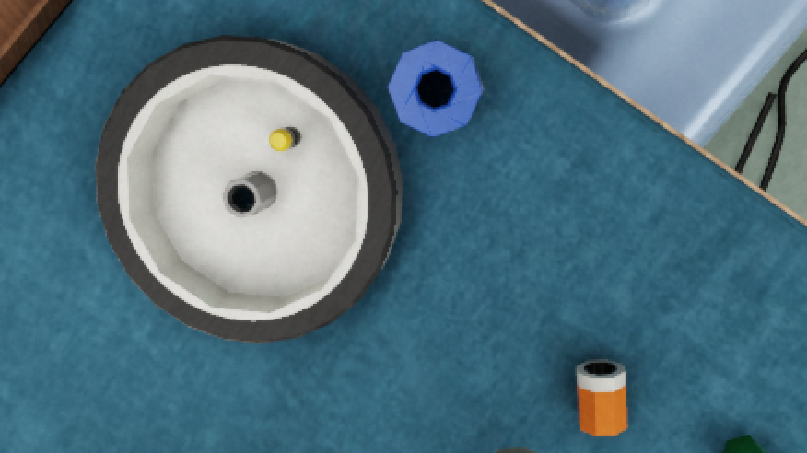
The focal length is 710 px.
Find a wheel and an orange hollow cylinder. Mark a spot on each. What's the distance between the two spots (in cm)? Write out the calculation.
Wheel: pixel (321, 205), depth ≈ 34.0 cm
Orange hollow cylinder: pixel (597, 396), depth ≈ 33.1 cm
Difference across the image ≈ 15.9 cm
Depth difference = 34.0 − 33.1 = 0.9 cm
Total distance = √(difference across the image² + depth difference²) = √(15.9² + 0.9²) = 15.9 cm
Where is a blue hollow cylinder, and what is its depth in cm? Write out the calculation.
Pixel: (417, 116)
Edges: (415, 128), (455, 48)
Size in the image = √((455 − 415)² + (128 − 48)²) = 89 px
Actual size ≈ 3.5 cm
Depth = focal length × actual size / size in the image = 710 × 3.5 / 89 = 27.9 cm
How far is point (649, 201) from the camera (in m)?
0.328
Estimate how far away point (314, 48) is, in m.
0.326
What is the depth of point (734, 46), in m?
0.795
